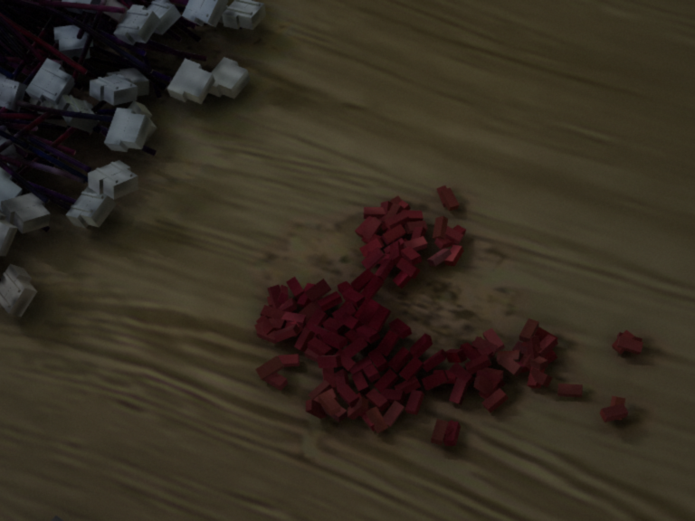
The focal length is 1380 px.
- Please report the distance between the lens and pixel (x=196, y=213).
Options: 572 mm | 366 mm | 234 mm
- 366 mm
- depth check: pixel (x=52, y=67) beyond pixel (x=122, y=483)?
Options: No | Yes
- Yes
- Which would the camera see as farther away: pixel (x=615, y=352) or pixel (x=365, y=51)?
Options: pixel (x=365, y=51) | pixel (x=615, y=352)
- pixel (x=365, y=51)
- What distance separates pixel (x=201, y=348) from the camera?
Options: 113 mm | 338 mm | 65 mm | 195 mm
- 338 mm
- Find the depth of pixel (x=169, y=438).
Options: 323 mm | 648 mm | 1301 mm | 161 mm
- 323 mm
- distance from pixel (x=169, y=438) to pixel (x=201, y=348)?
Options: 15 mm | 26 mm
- 26 mm
